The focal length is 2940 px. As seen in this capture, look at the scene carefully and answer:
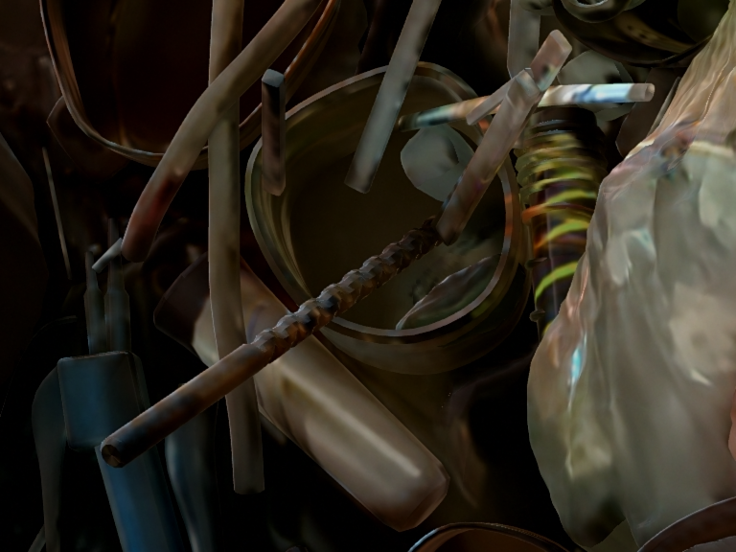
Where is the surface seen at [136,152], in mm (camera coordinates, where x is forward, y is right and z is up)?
(1594, -126, 67)

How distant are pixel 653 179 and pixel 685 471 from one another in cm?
14.2

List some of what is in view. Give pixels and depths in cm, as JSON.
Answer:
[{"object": "twisted rod", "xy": [165, 412], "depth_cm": 135.1}, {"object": "long bent rod", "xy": [226, 319], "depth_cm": 157.7}, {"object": "brownish cylinder", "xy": [322, 409], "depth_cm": 160.3}, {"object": "flat bar", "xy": [413, 33], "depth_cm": 150.2}, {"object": "curved rod", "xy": [145, 210], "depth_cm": 160.4}]

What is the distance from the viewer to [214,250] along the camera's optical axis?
1.574 m

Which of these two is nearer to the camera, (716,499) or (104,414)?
(716,499)

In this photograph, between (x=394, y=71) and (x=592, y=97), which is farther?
(x=394, y=71)

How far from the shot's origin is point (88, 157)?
67.04 inches

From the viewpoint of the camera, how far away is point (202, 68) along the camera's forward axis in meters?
1.650

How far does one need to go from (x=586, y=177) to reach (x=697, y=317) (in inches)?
5.54

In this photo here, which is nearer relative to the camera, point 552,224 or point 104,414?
point 552,224

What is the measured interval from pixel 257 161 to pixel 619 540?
0.274m

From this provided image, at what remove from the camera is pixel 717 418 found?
4.591ft

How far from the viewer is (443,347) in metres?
1.541

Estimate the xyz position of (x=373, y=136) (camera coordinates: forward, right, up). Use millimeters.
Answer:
(1528, 3, 73)

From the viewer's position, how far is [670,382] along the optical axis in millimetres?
1402

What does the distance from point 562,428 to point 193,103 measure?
329 mm

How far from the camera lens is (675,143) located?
1.393m

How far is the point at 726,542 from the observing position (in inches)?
55.07
